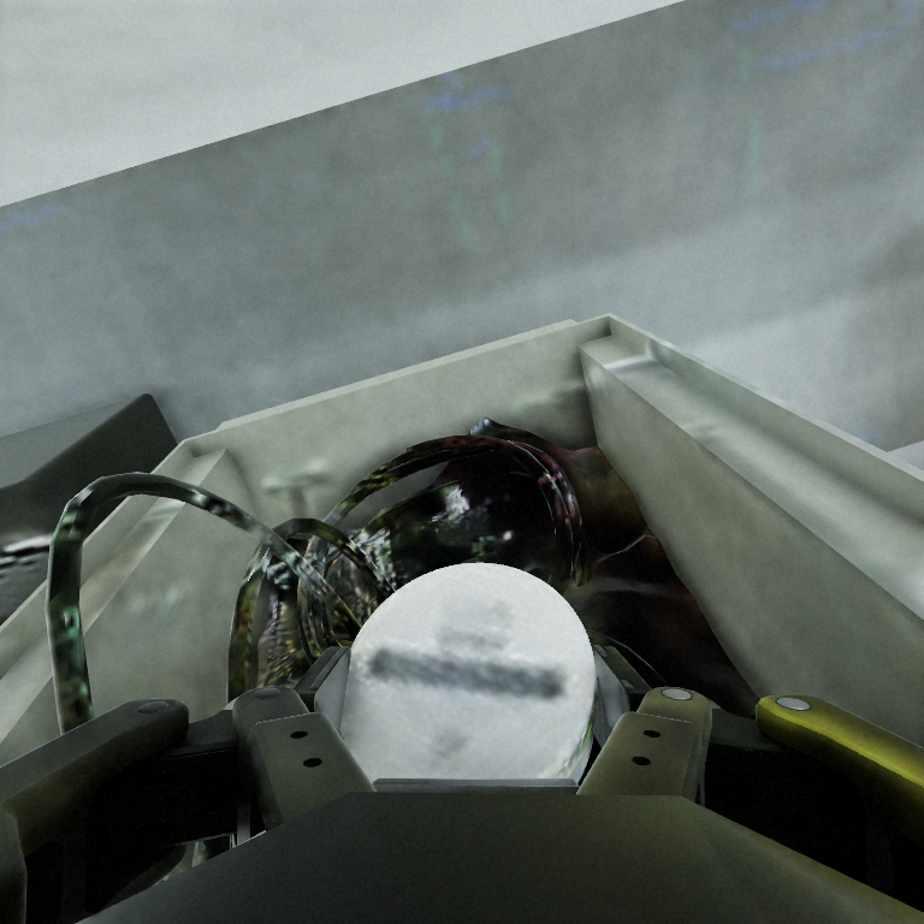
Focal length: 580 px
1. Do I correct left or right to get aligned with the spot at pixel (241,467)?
left
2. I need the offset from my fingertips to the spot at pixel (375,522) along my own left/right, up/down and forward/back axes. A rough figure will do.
left by 4 cm, up by 4 cm, forward by 11 cm
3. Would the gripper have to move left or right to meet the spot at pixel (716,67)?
right
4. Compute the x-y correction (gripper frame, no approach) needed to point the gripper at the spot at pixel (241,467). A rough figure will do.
left by 11 cm, up by 6 cm
